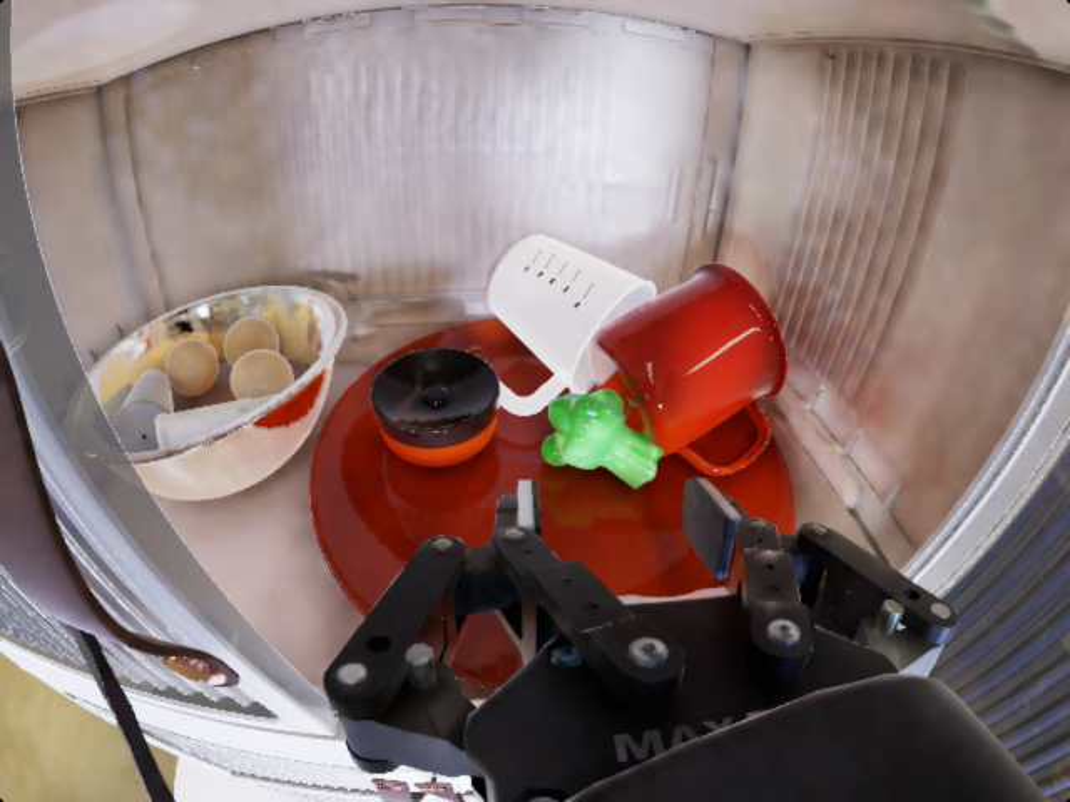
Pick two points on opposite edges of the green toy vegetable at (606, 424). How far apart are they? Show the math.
Physical span ~ 3.8 cm
Opposite edges: (595, 467), (616, 392)
Span in the image = sqrt((616 - 595)**2 + (467 - 392)**2) = 78 px
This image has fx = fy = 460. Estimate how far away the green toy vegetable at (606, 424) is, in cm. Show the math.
Distance from the camera = focal length * physical span / span in the image = 460 * 3.8 / 78 = 22.4 cm
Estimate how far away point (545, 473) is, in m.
0.236
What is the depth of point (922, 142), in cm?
12.3
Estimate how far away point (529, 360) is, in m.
0.316
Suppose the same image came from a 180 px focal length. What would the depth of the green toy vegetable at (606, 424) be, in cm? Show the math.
Distance from the camera = focal length * physical span / span in the image = 180 * 3.8 / 78 = 8.8 cm
